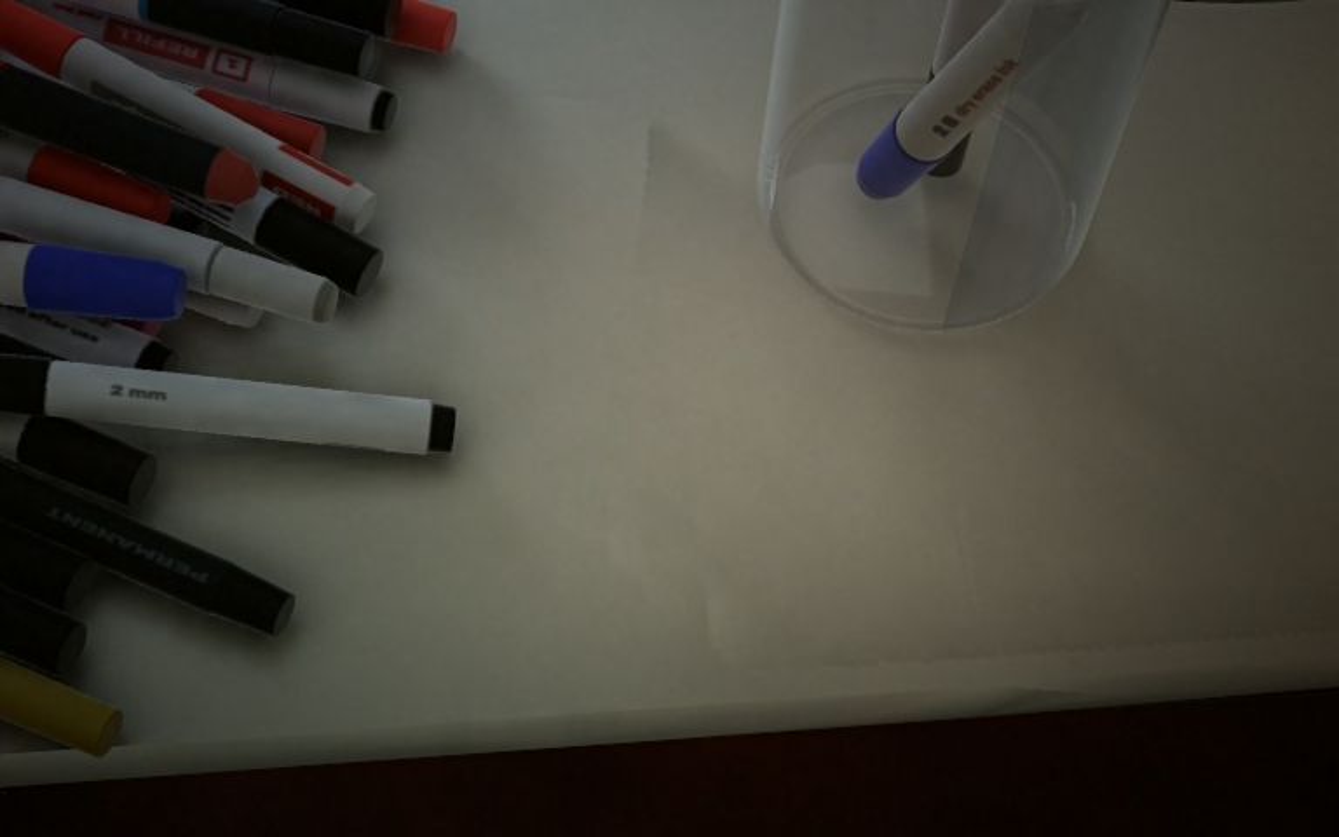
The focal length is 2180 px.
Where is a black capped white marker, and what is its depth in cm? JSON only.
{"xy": [227, 412], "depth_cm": 58.6}
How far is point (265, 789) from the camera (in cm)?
147.0
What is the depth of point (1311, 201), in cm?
66.5
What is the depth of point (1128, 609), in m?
0.591
